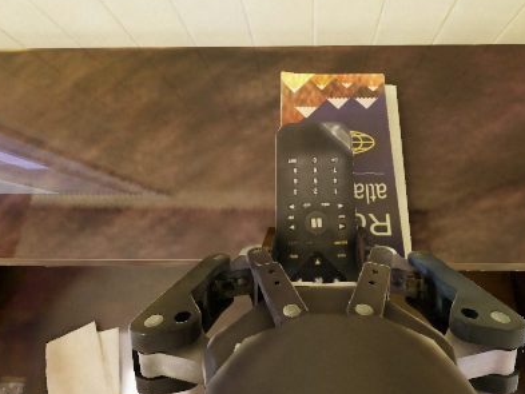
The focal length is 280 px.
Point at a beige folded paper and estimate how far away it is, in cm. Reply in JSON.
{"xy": [95, 358], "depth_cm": 48.0}
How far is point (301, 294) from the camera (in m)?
0.117
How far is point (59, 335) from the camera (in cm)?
49.6
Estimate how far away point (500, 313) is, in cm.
10.0
